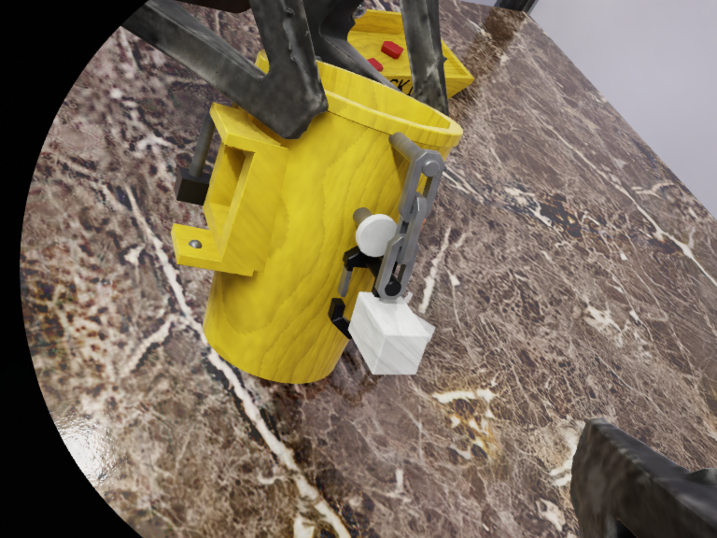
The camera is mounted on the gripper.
- gripper line to the spot at (418, 471), vertical (wrist cam) (mm): down: 147
- the spot at (233, 238) offset from fingertips (mm): left: 26, then up: 3, then forward: 78
- lateral correction for the spot at (591, 255) (mm): right: 179
